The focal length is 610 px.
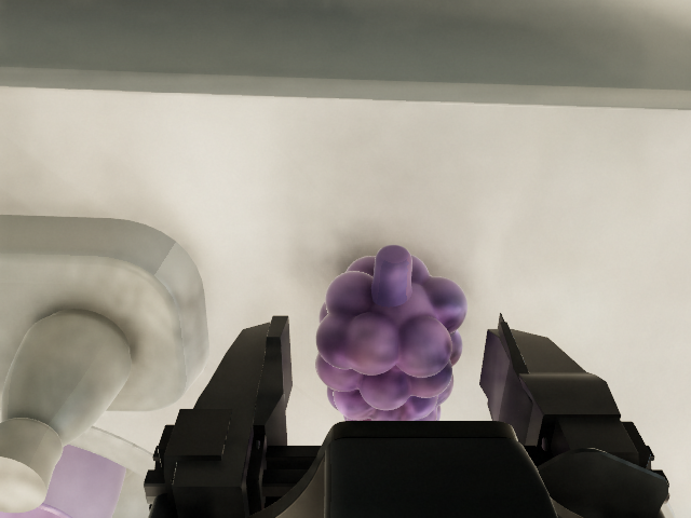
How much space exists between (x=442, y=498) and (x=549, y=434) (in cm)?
5.5

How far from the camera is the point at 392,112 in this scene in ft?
0.500

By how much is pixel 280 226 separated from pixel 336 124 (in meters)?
0.032

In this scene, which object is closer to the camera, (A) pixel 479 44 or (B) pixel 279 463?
(B) pixel 279 463

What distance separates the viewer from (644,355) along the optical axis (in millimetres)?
191

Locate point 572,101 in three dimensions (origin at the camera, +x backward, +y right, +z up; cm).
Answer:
(-15.4, 5.7, 3.9)

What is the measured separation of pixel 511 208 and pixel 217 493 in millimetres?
104

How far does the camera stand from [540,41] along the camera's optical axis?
0.763ft

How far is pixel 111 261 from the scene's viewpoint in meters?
0.157

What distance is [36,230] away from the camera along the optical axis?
16.2 centimetres

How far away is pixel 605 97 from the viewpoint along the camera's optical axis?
0.159 metres

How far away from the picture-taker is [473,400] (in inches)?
7.90

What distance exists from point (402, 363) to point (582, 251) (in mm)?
65

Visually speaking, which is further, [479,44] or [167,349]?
[479,44]

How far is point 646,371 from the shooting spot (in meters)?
0.195

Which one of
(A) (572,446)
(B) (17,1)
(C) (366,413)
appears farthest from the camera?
(B) (17,1)

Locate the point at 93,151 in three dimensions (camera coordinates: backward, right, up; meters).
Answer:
(-0.157, -0.064, 0.027)
